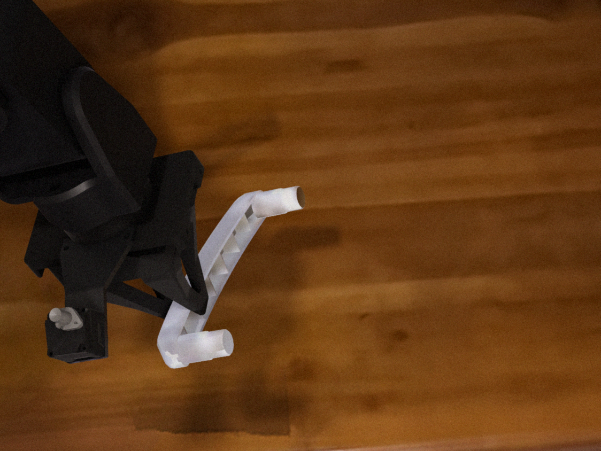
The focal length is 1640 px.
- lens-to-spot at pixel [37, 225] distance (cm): 96
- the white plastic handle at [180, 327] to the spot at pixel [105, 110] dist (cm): 16
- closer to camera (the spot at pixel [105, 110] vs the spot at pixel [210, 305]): spot at pixel [105, 110]
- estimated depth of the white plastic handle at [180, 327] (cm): 98
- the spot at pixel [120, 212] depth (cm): 90
